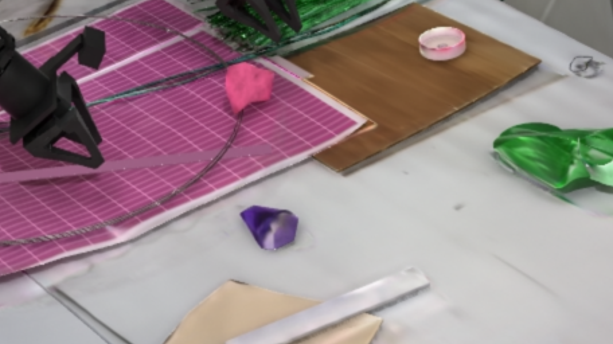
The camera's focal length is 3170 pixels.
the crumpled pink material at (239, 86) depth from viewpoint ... 3.49 metres
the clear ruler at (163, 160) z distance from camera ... 3.44 metres
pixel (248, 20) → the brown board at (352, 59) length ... 0.13 metres
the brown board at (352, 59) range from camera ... 3.60 metres
